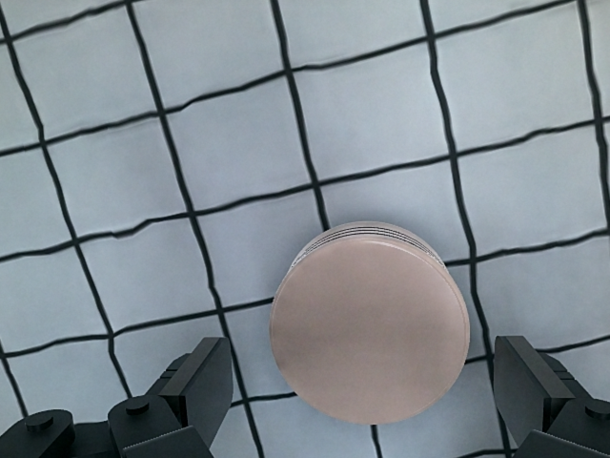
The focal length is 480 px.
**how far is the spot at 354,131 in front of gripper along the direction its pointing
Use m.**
0.03 m

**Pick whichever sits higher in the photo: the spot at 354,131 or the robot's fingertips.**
the spot at 354,131

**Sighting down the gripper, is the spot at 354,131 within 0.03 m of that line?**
no

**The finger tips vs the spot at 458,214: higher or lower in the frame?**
lower

